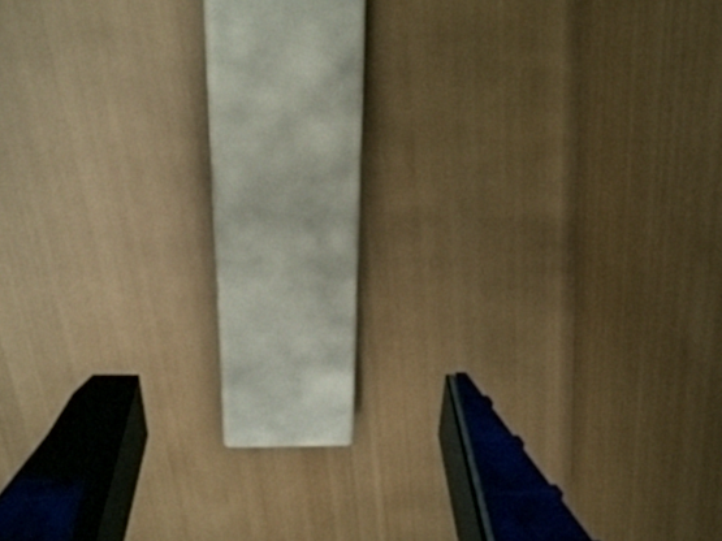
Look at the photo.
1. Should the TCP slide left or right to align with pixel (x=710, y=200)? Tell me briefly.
For pixel (x=710, y=200), it's right.
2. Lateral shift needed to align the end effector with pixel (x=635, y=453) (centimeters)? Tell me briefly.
Around 6.7 centimeters to the right.
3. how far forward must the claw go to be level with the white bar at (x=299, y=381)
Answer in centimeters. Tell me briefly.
The white bar at (x=299, y=381) is 4.0 centimeters ahead.
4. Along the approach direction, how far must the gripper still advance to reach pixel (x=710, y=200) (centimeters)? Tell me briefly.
1.1 centimeters or so.
